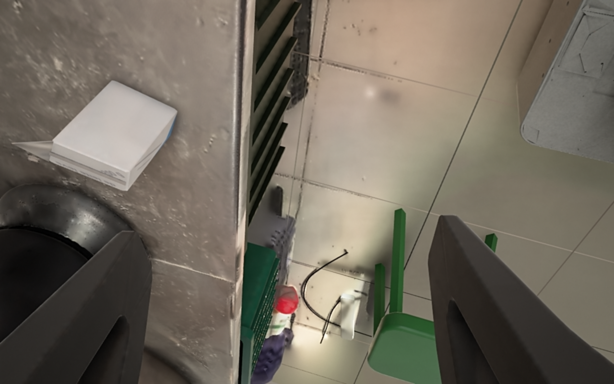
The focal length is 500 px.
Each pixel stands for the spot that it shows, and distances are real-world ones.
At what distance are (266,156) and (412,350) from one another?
34.88 inches

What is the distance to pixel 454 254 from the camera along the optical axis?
81mm

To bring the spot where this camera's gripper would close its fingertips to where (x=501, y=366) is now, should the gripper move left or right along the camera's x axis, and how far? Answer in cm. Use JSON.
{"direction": "right", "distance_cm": 2.9}

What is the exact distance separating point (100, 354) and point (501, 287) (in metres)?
0.066

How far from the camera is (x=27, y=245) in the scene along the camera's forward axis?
0.514m

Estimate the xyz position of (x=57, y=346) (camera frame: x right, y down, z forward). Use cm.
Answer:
(-3.2, 2.0, 6.4)

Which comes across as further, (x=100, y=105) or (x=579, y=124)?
(x=579, y=124)

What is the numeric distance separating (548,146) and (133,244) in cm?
117.9

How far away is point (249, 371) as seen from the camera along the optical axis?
1185mm

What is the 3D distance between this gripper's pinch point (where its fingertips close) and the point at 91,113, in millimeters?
351

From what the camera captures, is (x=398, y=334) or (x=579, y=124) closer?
(x=579, y=124)

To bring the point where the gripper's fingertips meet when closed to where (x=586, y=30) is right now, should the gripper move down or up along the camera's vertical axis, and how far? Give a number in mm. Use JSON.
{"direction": "up", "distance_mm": 311}

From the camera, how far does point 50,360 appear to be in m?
0.062

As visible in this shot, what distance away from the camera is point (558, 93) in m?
1.027

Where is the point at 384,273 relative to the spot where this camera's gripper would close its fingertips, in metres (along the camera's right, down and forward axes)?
(0.302, 0.303, 1.821)

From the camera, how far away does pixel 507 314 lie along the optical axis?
63mm

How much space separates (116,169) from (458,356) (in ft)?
1.102

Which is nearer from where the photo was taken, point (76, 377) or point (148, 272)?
point (76, 377)

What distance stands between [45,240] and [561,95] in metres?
0.978

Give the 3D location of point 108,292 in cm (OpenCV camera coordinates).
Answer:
(-3.1, 1.6, 7.8)

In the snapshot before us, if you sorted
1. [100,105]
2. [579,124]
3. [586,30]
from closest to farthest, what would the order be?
[100,105]
[586,30]
[579,124]

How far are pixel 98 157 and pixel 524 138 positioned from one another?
98.9cm

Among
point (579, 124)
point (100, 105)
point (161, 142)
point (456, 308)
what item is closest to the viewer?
point (456, 308)

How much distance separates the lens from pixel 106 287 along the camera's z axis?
7.8cm

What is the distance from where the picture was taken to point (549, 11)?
1089 mm

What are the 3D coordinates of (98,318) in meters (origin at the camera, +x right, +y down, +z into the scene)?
(-0.032, 0.019, 0.075)

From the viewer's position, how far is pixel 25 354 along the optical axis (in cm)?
6.1
